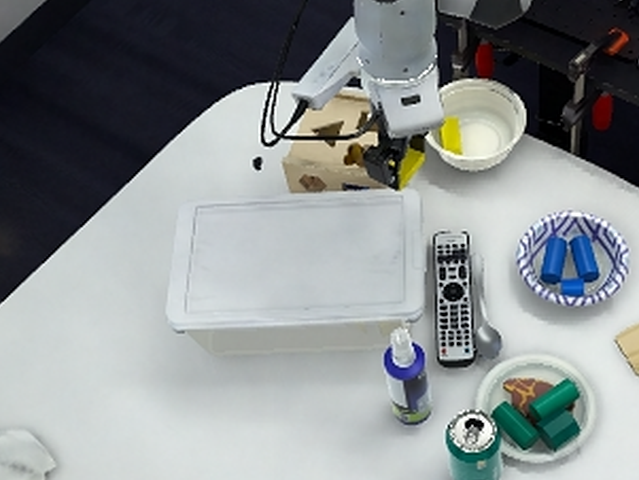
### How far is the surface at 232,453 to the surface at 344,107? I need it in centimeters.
~50 cm

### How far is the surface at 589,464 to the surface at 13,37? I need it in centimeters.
~204 cm

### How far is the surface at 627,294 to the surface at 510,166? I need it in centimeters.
~27 cm

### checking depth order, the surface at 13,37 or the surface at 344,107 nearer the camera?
The surface at 344,107

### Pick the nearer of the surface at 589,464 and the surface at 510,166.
The surface at 589,464

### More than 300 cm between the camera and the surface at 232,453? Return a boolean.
False

